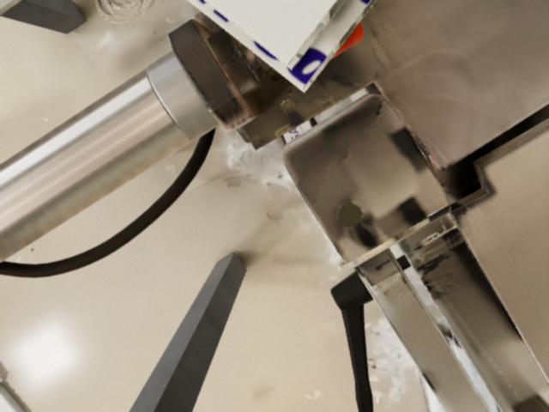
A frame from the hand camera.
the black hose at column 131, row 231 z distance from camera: 0.292 m
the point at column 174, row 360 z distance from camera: 0.728 m
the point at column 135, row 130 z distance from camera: 0.237 m
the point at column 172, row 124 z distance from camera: 0.238 m
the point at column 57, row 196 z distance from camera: 0.244 m
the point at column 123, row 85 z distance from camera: 0.244 m
